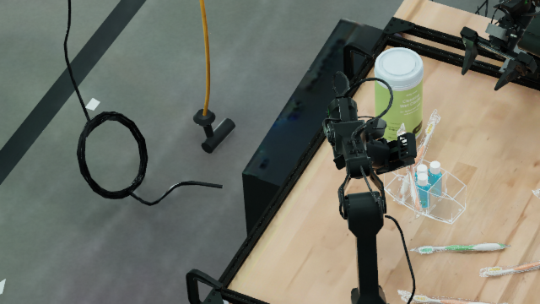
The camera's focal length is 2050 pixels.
* **which nearer the point at <114, 174> or the clear plastic divided holder near <449, 199>:** the clear plastic divided holder near <449, 199>
* **which nearer the point at <47, 161> or the point at <499, 135>:** the point at <499, 135>
* **which nearer the point at <252, 51> or the orange toothbrush near <431, 126>:** the orange toothbrush near <431, 126>
* **which nearer the point at <516, 236> or the point at <3, 104>:** the point at <516, 236>
* **measured depth of the green toothbrush near <423, 248>:** 438 centimetres
* **the point at <489, 198> depth:** 450 centimetres
